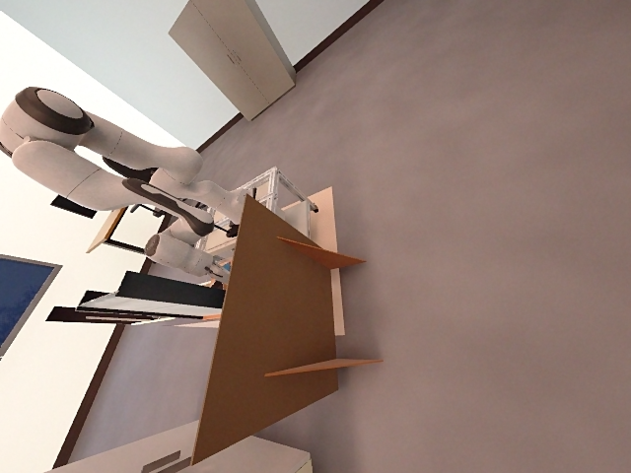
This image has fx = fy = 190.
From the viewpoint of this shot, is the spot at 421,126 under 700 mm away?
no
Please tell me the depth of the spot at 512,101 as seen from the camera. (Unit: mm) Number only.
1021
How far does the camera sit from the spot at 478,101, in mm? Number only.
1125
